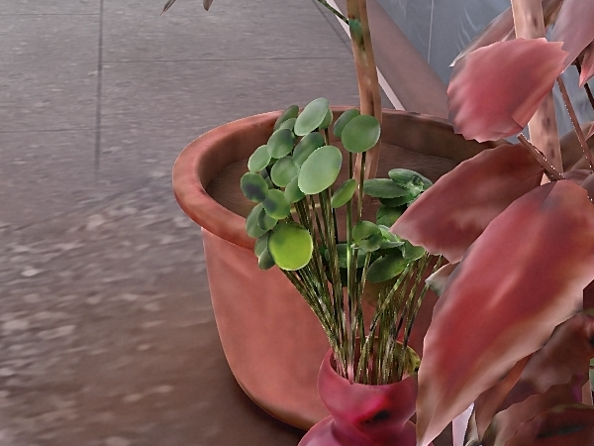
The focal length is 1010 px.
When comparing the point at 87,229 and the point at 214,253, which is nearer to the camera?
the point at 214,253

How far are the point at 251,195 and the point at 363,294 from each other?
0.135 meters

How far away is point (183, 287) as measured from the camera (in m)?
0.943

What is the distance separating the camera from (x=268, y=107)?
1.414 meters

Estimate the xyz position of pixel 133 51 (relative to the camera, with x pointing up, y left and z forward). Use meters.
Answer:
(0.275, 0.261, 1.650)

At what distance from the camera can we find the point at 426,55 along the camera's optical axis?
155.7 cm

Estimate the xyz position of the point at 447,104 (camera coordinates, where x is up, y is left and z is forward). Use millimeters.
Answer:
(31, -39, 260)

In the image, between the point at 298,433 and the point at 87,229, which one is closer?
the point at 298,433

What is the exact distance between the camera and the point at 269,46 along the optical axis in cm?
169.7

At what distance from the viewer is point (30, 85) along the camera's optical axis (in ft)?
4.843

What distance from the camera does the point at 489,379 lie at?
0.632 ft

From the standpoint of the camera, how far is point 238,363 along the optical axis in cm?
74.0

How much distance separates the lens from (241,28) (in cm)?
179.6

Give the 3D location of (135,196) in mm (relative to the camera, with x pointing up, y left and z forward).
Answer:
(29, 178, 1130)

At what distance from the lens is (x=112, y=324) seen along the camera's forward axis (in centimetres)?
88.3

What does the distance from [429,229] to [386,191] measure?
305mm

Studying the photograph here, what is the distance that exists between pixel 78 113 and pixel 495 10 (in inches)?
22.22

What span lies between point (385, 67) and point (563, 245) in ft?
4.444

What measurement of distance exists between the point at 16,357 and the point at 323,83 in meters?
0.800

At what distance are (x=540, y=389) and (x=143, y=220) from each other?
81.9cm
